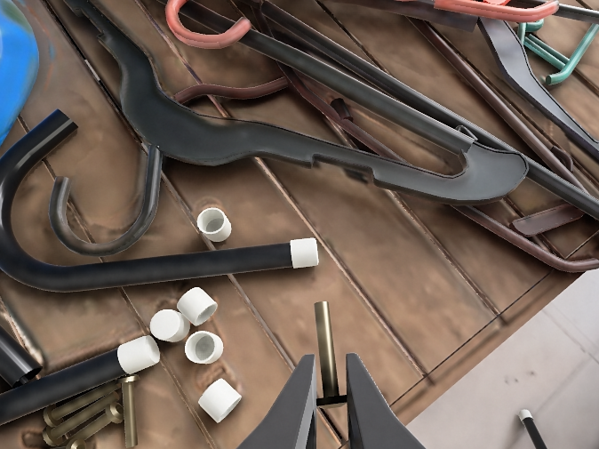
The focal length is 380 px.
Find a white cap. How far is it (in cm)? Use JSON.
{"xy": [203, 346], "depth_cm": 18.5}
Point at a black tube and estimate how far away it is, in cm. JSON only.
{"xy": [125, 362], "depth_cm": 17.1}
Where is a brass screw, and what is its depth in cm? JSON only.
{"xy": [327, 345], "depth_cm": 11.3}
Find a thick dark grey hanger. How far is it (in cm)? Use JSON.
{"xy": [203, 148], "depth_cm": 20.4}
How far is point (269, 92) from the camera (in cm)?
22.7
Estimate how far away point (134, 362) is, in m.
0.172
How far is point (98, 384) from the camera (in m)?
0.173
